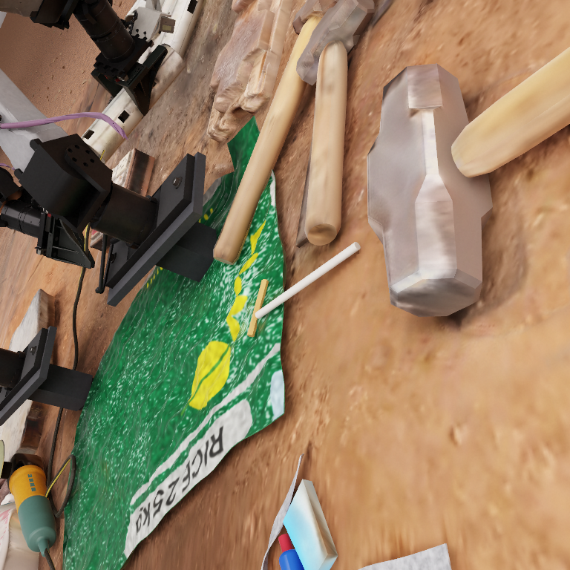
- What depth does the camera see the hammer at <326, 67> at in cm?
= 64.5
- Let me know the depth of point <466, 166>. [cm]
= 37.4
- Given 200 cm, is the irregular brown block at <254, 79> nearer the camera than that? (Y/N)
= Y
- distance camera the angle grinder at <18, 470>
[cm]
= 118.9
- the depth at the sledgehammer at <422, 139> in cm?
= 38.0
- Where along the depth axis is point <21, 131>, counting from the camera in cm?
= 72.5
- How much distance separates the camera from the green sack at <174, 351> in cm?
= 81.0
